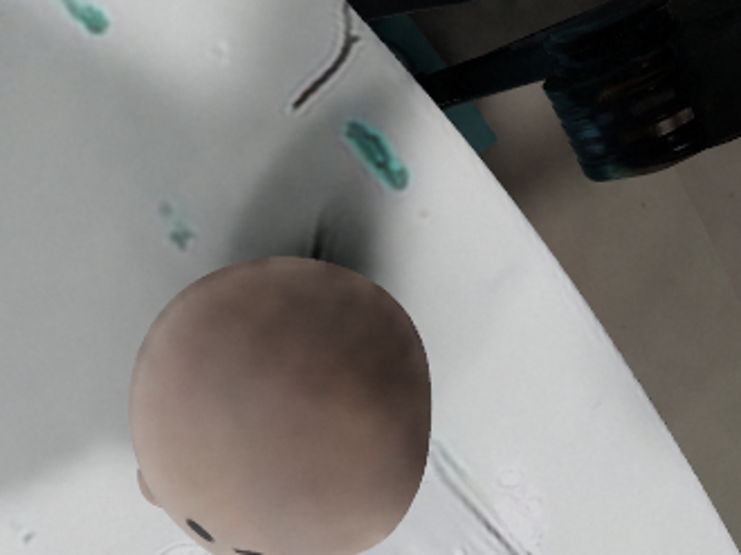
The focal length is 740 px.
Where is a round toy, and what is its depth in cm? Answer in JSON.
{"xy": [317, 378], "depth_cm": 17.7}
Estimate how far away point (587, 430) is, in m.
0.27
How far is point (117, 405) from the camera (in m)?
0.26
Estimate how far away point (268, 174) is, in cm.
22.9
